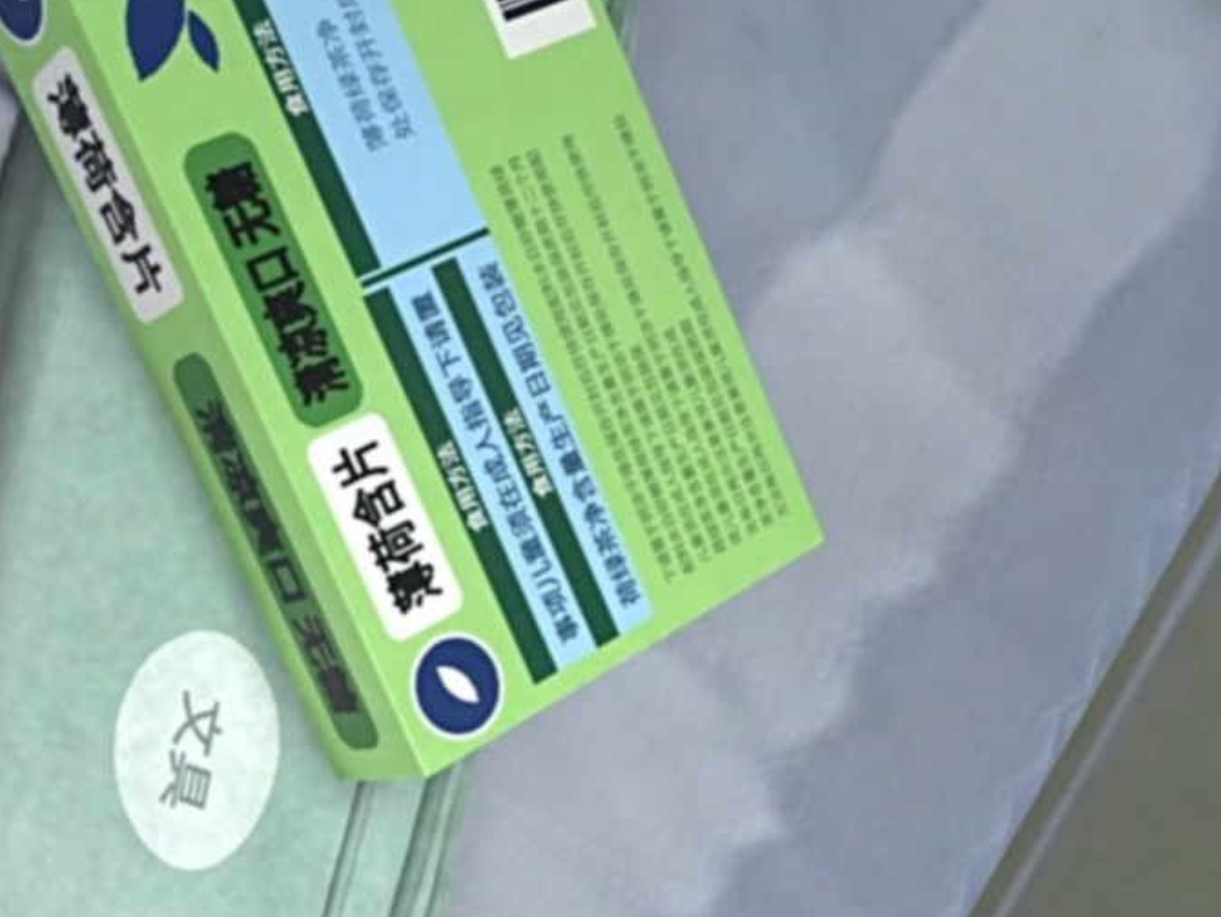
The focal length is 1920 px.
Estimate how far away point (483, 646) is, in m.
0.246
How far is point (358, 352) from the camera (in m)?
0.241
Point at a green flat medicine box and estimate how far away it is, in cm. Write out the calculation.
Pixel: (418, 164)
Edge pixels: (134, 342), (644, 107)
Apparent size = √((644 - 134)² + (342 - 107)²) = 562 px
Real size ≈ 7.8 cm
Depth = focal length · real size / apparent size = 1920 · 7.8 / 562 = 26.6 cm
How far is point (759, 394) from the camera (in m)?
0.271
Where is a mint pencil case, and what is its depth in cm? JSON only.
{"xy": [44, 644], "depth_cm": 24.6}
